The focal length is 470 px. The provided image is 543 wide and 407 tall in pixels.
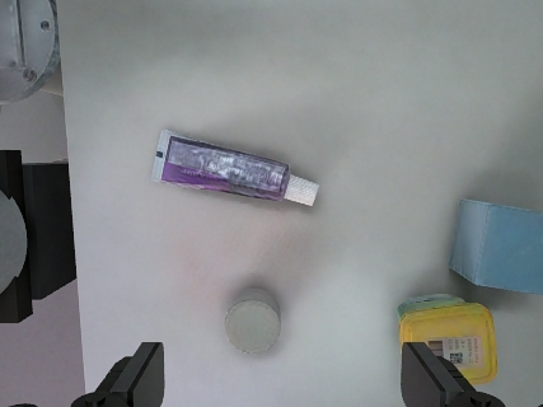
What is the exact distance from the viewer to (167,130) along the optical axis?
45.8cm

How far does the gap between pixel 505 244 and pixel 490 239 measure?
0.014 m

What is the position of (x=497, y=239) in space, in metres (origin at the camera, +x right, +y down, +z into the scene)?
(0.192, 0.031, 0.396)

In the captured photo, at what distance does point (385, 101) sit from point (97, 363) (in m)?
0.399

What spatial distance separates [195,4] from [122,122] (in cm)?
13.5

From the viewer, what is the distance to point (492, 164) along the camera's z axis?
0.458 meters

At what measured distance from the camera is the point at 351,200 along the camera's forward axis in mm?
464

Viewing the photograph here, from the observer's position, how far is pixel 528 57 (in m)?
0.446

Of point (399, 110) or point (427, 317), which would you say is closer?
point (427, 317)

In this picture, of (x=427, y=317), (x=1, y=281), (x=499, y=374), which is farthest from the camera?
(x=499, y=374)

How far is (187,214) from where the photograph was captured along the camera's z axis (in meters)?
0.469

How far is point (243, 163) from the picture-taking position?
1.429 feet

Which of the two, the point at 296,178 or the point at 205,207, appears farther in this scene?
the point at 205,207

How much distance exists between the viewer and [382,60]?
450mm

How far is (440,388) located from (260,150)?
35.1cm

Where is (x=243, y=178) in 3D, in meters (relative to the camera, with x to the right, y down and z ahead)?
(-0.026, -0.023, 0.435)

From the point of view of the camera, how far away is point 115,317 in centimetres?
48.2
